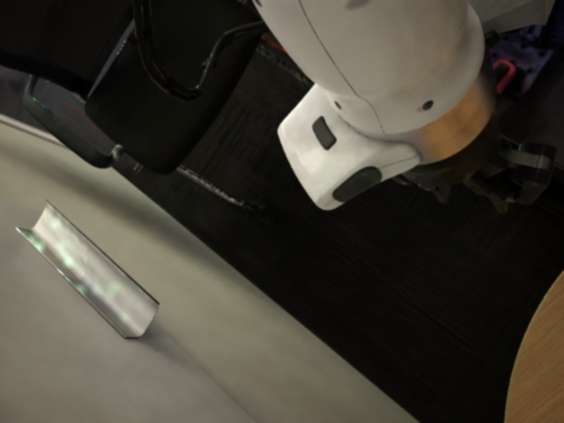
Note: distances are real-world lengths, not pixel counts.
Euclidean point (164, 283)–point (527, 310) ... 0.87m
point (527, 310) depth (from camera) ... 1.46m
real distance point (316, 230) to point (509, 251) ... 0.54m
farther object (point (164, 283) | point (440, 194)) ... point (164, 283)
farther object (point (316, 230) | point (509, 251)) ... point (316, 230)
